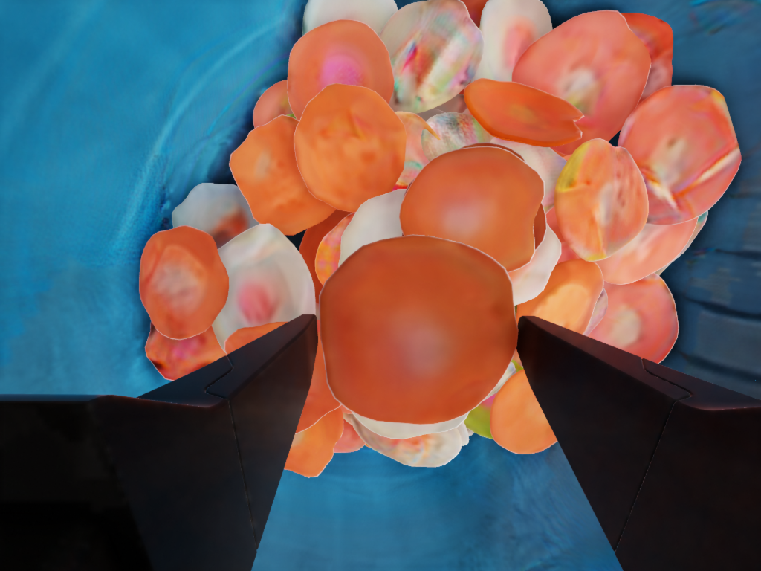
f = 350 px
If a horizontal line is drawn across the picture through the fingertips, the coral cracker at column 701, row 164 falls above it.
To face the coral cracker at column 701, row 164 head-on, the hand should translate 6.3 inches to the right and 1.8 inches up.
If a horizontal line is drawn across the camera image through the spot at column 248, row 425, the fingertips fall above it.
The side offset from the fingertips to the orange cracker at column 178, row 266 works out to 4.8 inches to the left.
